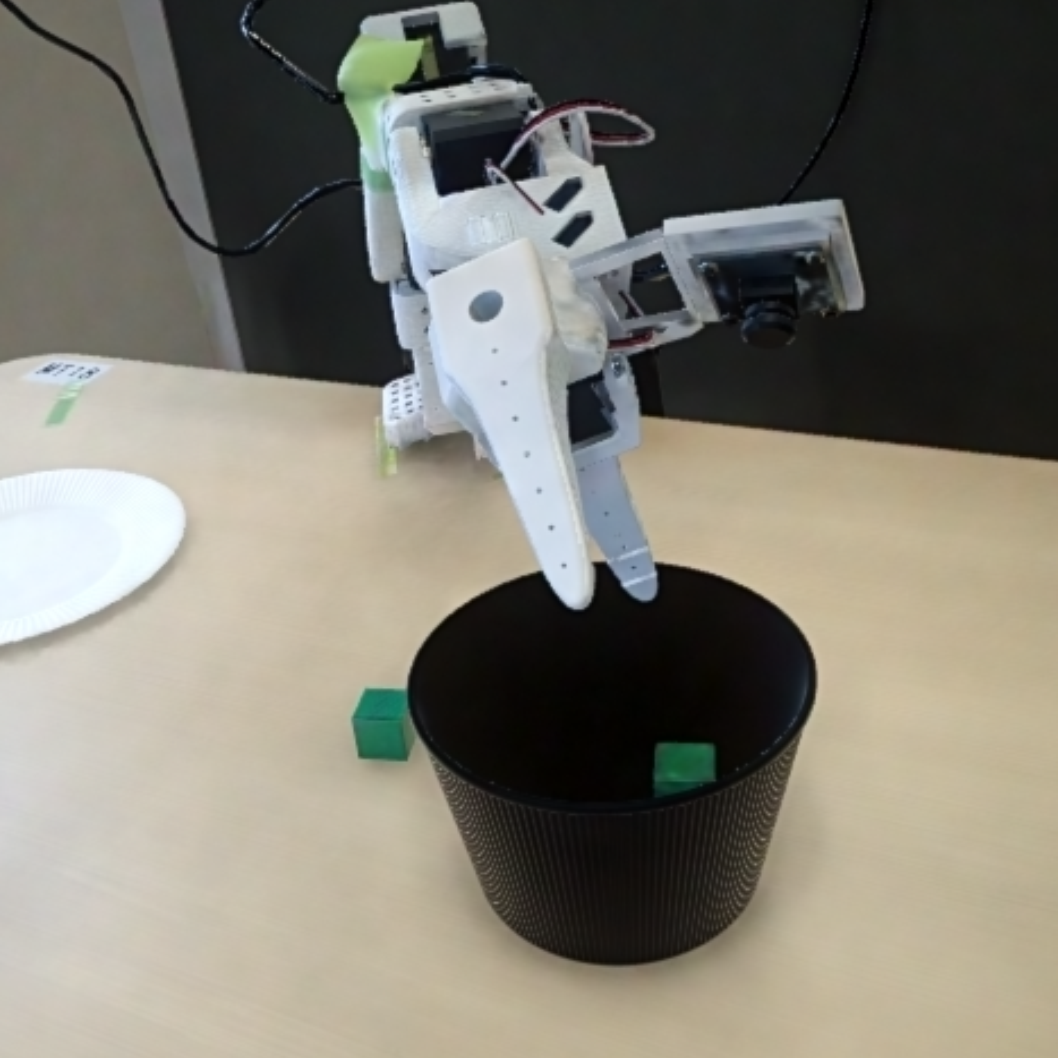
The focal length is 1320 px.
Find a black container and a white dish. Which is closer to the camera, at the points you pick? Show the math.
Black container: at (522, 780), depth: about 48.5 cm
White dish: at (50, 574), depth: about 67.8 cm
Depths: 48.5 < 67.8
Closer to the camera: black container
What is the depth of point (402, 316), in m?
0.651
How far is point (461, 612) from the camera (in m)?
0.450
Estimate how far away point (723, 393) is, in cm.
115.3
